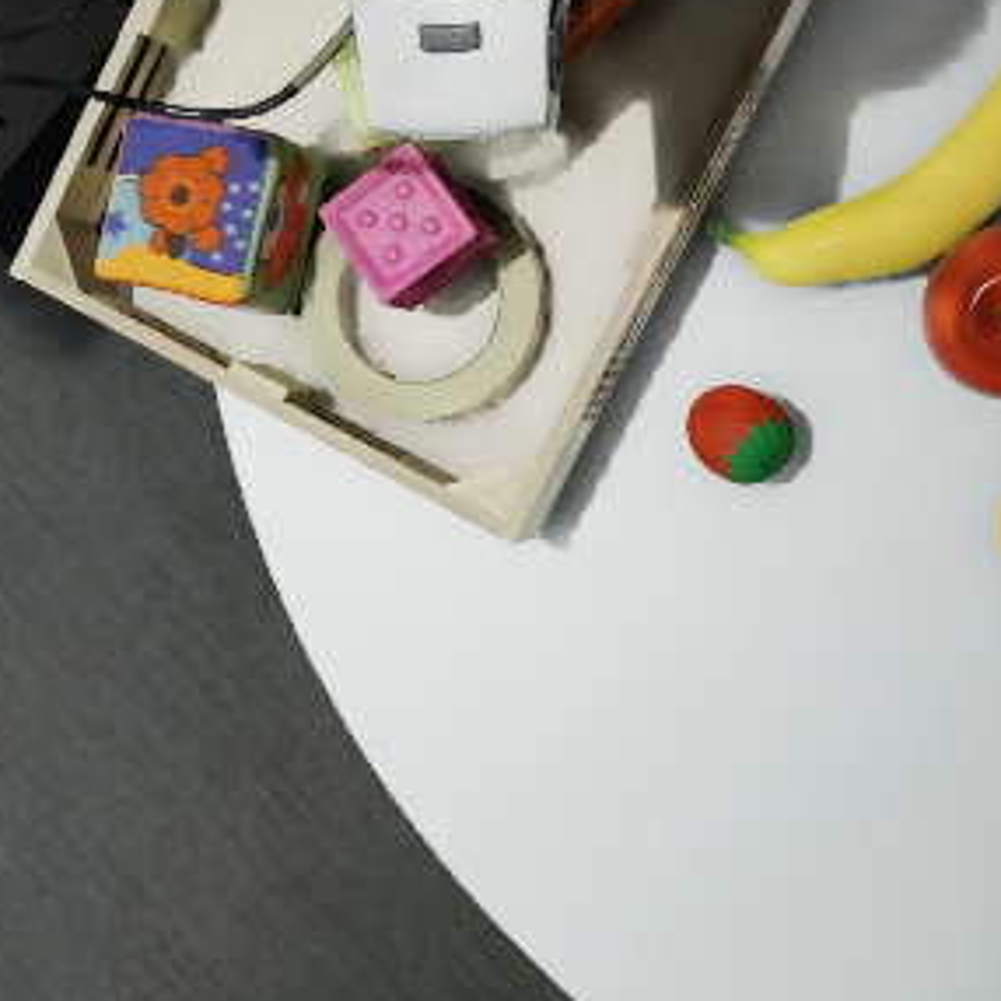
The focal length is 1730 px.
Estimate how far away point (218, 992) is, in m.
1.628
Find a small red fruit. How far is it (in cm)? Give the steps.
Pixel: (757, 453)
Edge pixels: (700, 392), (780, 472)
Size in pixels = sqrt((780 - 700)^2 + (472 - 392)^2) = 113 px
Actual size: about 4.9 cm
Distance from the camera = focal length * actual size / size in pixels = 1730 * 4.9 / 113 = 75.0 cm
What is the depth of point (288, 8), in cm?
85.2
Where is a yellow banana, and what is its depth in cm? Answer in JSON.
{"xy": [873, 239], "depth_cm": 72.8}
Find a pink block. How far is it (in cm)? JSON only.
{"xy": [411, 250], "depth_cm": 76.1}
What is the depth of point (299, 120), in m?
0.849
